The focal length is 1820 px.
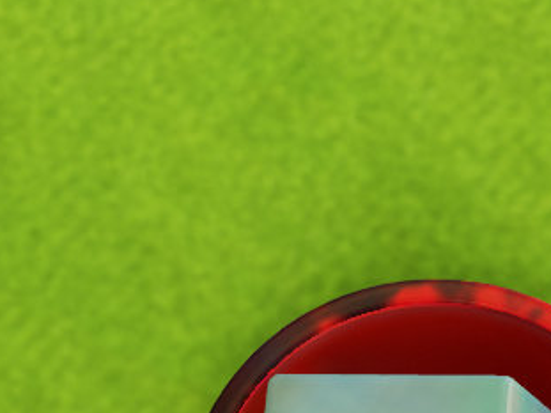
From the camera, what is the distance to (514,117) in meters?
0.208

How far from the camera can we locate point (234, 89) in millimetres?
210

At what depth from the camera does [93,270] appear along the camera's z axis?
7.99 inches

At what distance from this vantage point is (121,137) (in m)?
0.209

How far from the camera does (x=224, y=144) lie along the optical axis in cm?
20.8

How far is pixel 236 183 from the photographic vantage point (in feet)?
0.677

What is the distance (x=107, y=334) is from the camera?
20.0 cm
